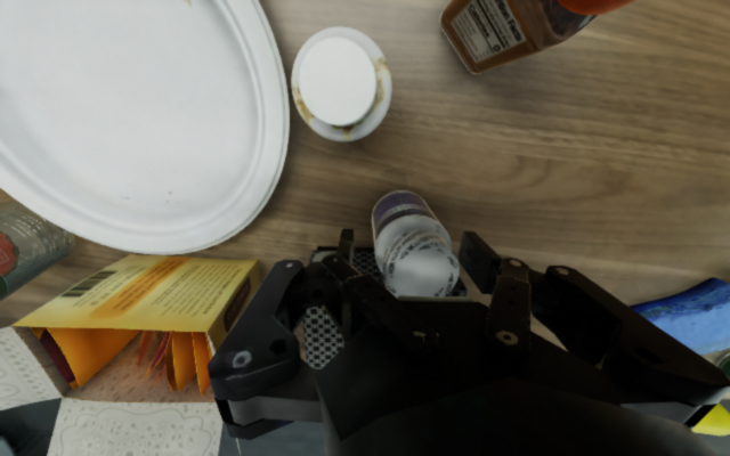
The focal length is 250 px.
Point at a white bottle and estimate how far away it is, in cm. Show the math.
Position in the image: (395, 212)
Edge pixels: (373, 236), (434, 215)
Span in pixels = sqrt((434 - 373)^2 + (236 - 215)^2) = 65 px
True span ≈ 4.1 cm
Depth = focal length * true span / span in pixels = 250 * 4.1 / 65 = 15.8 cm
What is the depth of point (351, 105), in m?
0.087
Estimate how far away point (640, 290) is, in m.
0.241
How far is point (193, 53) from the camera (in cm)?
15.9
